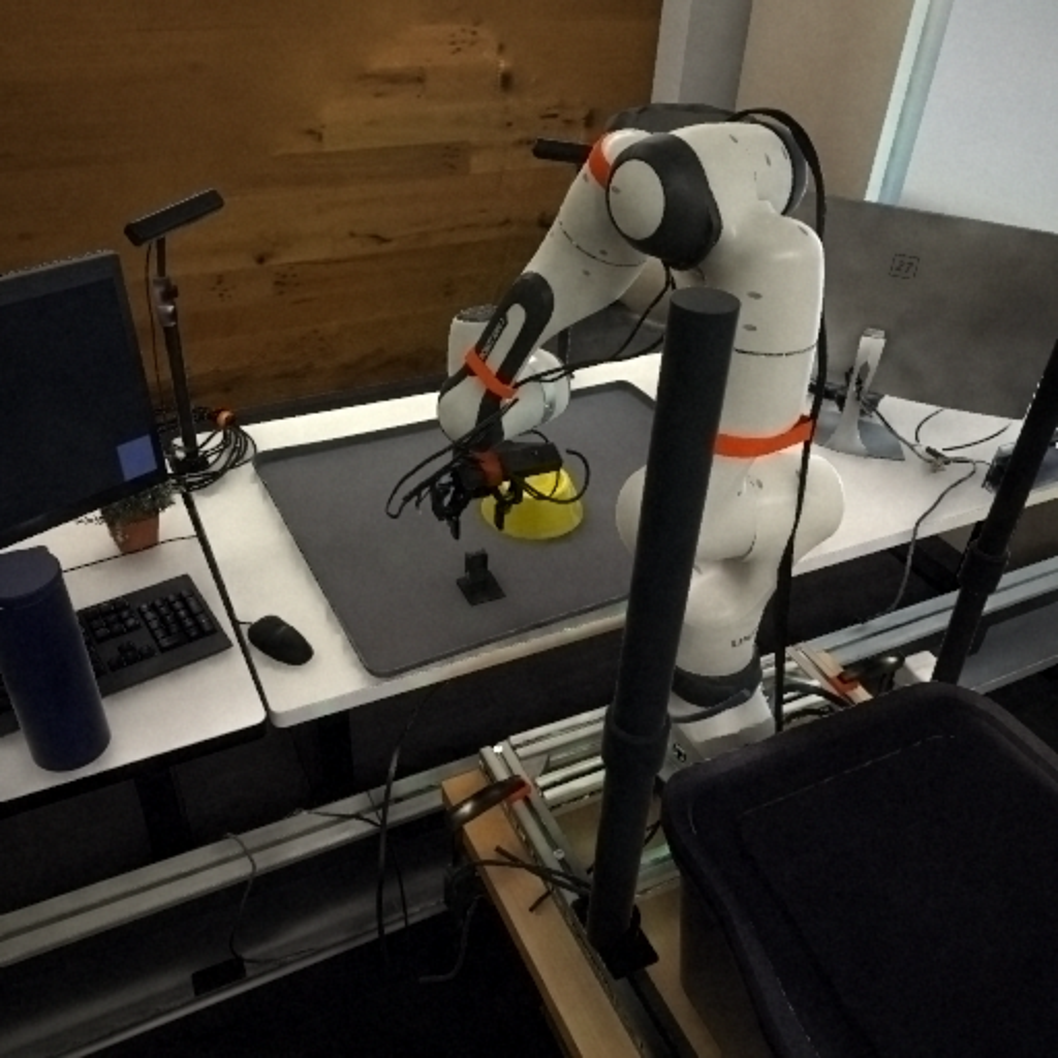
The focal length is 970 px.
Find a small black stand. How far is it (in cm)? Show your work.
Location: (472, 585)
Edge pixels: (465, 551), (486, 600)
Apparent size = sqrt((486 - 465)**2 + (600 - 551)**2) = 53 px
Real size ~ 8.1 cm
Depth = focal length * real size / apparent size = 970 * 8.1 / 53 = 148.2 cm
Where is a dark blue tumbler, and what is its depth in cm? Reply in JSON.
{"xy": [60, 707], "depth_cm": 110.3}
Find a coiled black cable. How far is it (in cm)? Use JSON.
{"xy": [199, 416], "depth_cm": 183.0}
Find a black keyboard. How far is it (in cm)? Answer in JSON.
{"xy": [122, 660], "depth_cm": 129.1}
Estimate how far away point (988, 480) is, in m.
1.812
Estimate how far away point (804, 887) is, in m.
0.837
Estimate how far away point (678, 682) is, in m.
1.118
